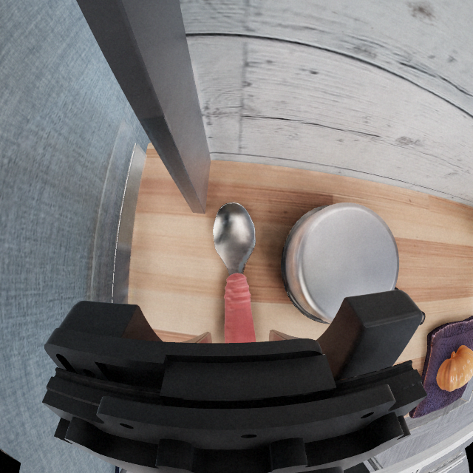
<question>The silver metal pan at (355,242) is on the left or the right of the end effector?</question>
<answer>The answer is right.</answer>
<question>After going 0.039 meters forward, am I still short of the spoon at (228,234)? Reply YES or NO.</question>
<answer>YES.</answer>
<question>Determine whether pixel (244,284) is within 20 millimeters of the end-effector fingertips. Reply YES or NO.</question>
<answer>NO.</answer>
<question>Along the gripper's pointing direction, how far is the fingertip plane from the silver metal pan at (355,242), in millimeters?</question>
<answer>Something like 25 millimeters.</answer>
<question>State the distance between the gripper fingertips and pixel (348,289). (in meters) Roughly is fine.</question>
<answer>About 0.08 meters straight-line.</answer>
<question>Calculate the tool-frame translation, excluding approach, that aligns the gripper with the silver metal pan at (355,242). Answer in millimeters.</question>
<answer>The gripper should go 82 millimeters right and 59 millimeters up.</answer>
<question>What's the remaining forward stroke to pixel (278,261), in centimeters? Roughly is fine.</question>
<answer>Pixel (278,261): 4 centimeters.</answer>
